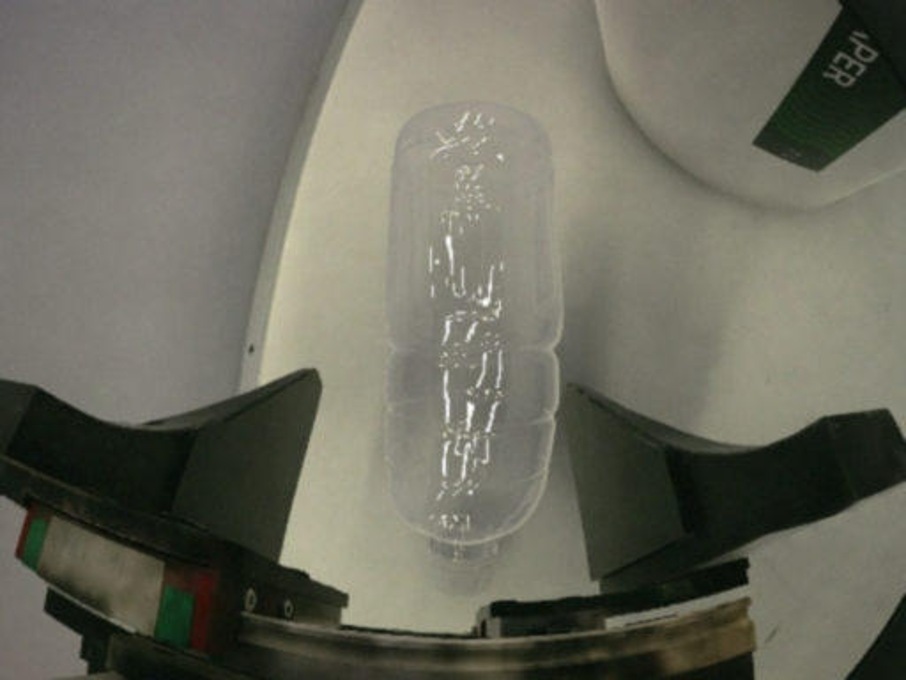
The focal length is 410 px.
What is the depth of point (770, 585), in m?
0.141
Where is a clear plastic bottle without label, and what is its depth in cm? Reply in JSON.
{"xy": [464, 243], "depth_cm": 12.8}
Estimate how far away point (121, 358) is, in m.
0.179
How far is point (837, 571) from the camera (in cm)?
12.5
